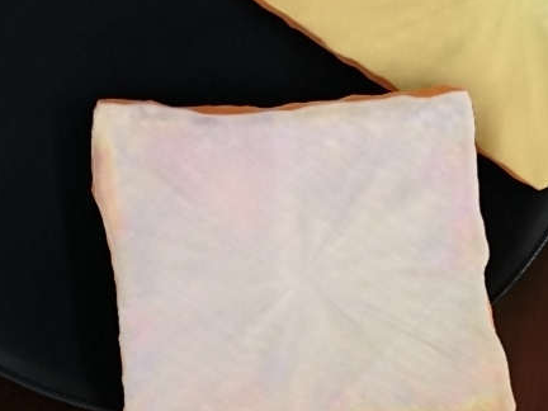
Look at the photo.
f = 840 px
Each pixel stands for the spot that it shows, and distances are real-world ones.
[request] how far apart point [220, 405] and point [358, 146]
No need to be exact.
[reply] 4 inches.
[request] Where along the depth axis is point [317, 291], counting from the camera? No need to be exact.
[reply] 10 inches.
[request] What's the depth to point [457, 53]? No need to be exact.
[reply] 10 inches.
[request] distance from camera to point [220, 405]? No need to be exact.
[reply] 10 inches.
